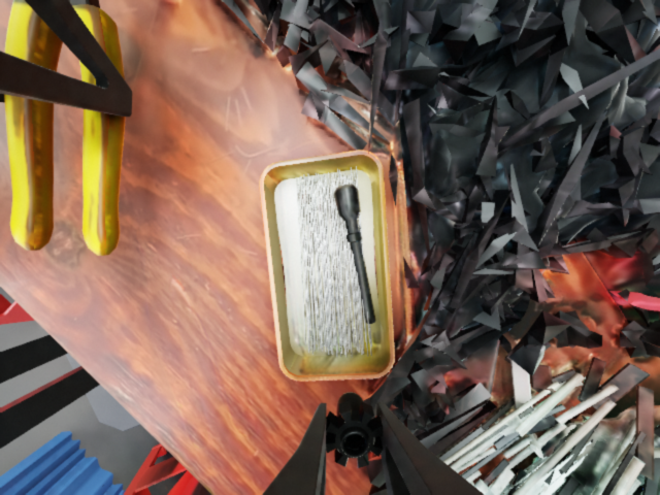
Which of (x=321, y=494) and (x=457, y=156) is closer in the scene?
(x=321, y=494)

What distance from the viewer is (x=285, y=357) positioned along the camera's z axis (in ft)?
0.437

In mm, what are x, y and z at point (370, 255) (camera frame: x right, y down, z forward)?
(29, 5, 141)

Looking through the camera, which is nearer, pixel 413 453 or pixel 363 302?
pixel 413 453

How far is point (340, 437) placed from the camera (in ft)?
0.271

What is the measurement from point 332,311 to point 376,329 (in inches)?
1.39

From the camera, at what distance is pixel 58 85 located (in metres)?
0.074

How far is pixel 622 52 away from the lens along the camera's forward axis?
0.296ft

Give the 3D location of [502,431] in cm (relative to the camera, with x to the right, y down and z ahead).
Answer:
(11.6, 12.4, 13.4)

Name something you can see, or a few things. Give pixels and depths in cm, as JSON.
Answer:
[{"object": "black hub", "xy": [347, 425], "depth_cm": 8.3}, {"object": "yellow handled pliers", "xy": [38, 232], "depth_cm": 10.5}, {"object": "white strip", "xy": [523, 383], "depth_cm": 13.3}]

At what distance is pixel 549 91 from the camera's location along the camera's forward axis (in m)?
0.102

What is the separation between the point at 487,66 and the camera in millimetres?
108

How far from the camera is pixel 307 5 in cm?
11.9

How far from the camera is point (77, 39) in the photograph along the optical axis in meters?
0.079

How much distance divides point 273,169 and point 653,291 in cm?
26.0

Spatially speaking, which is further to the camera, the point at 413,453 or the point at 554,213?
the point at 554,213

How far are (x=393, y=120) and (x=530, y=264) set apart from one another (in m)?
0.119

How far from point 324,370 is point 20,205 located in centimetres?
18.8
